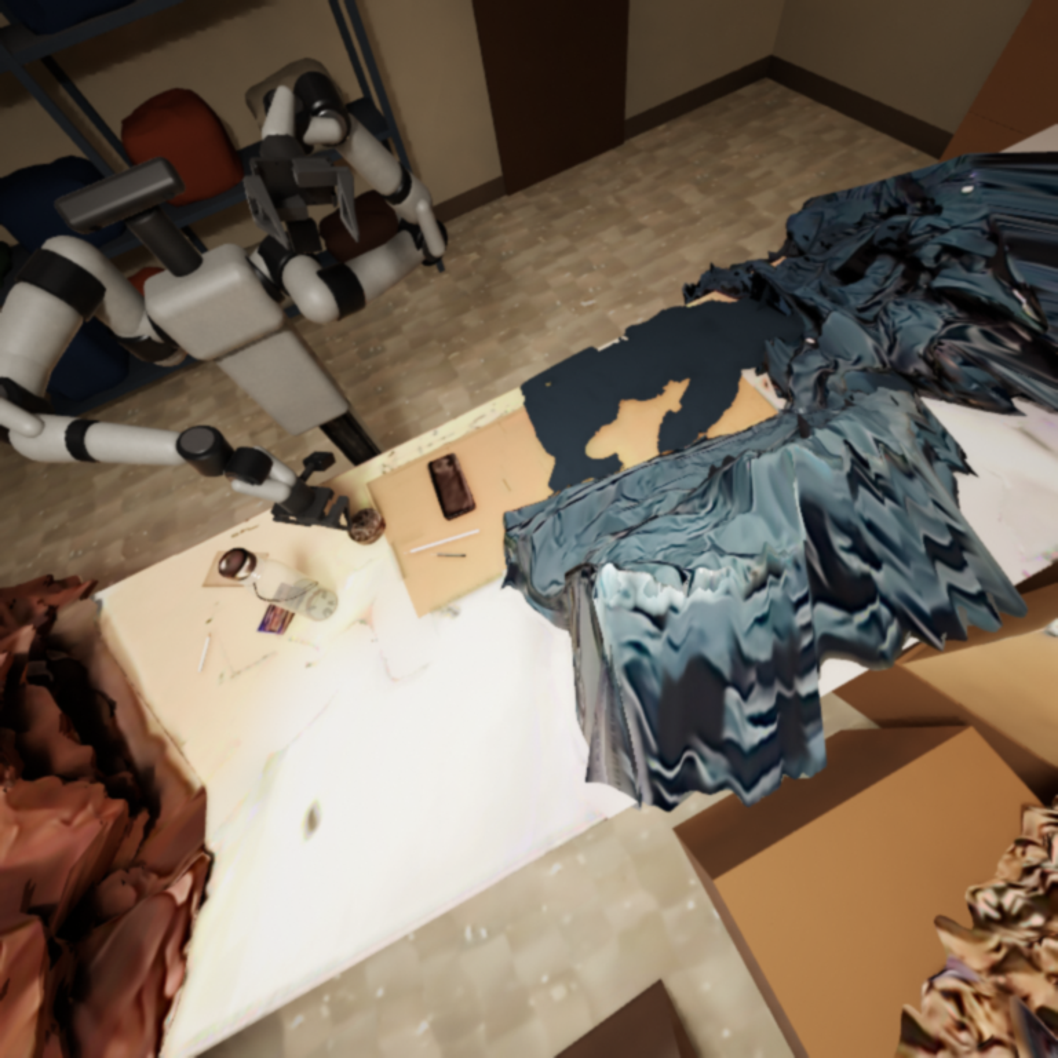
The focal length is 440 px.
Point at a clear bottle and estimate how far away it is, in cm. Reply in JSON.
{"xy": [270, 583], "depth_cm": 76.4}
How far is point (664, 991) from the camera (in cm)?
122.5
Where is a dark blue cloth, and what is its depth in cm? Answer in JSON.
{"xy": [609, 375], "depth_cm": 107.2}
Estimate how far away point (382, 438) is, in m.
2.330
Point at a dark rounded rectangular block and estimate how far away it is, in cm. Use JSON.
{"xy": [452, 486], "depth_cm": 101.3}
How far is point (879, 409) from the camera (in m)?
0.827
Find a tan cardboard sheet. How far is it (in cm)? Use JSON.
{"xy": [504, 449], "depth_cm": 105.5}
